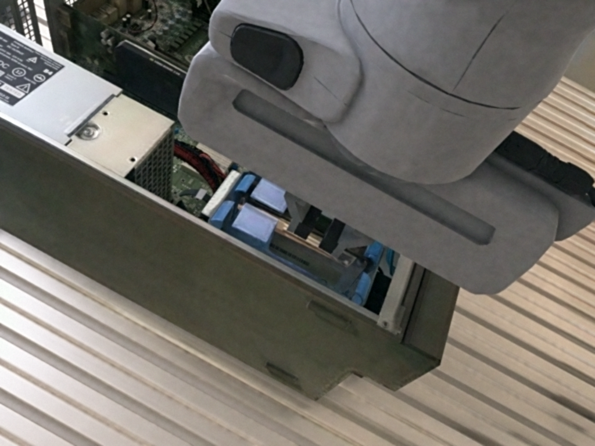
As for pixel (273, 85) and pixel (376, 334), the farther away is pixel (376, 334).
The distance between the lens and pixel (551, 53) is 15.4 cm.
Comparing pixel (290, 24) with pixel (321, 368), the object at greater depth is pixel (321, 368).
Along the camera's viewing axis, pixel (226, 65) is 21.3 cm out.
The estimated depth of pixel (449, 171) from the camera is 19.6 cm.
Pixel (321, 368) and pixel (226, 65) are 24.6 cm apart.
